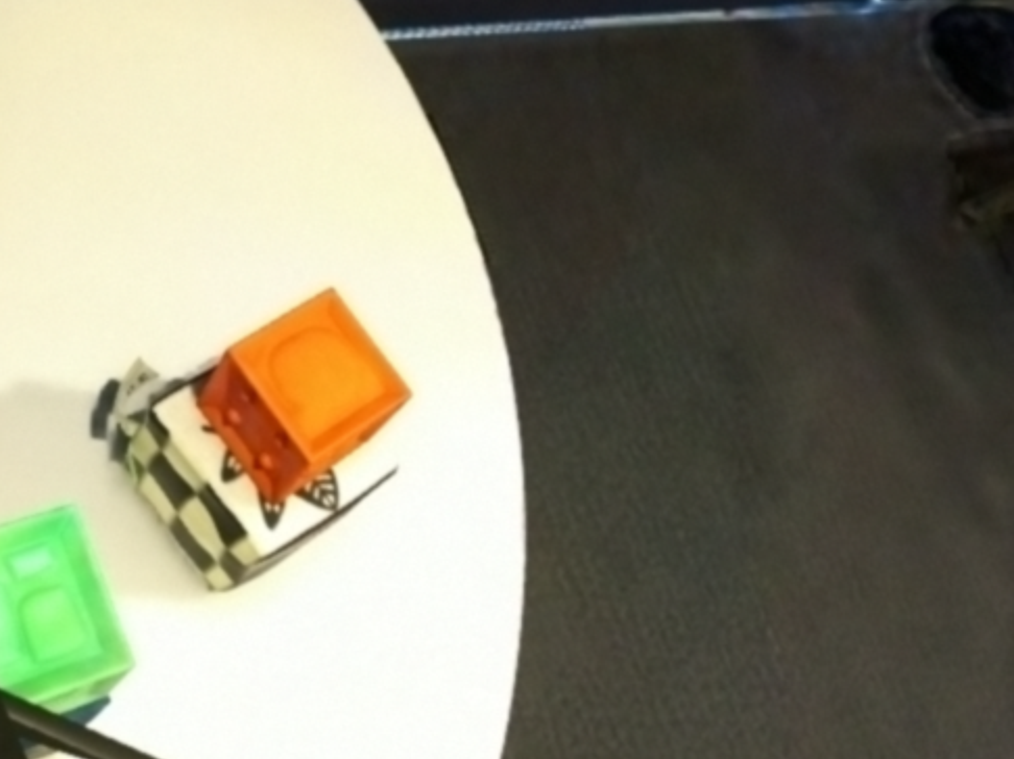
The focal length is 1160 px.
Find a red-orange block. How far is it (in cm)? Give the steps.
Position in the image: (293, 403)
Endpoints: (227, 447), (372, 339)
Size in pixels = sqrt((372 - 227)^2 + (447 - 339)^2) = 181 px
Real size: about 7.3 cm
Distance from the camera = focal length * real size / size in pixels = 1160 * 7.3 / 181 = 46.8 cm
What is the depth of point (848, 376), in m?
1.806
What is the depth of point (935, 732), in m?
1.637
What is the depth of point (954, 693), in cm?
167.5
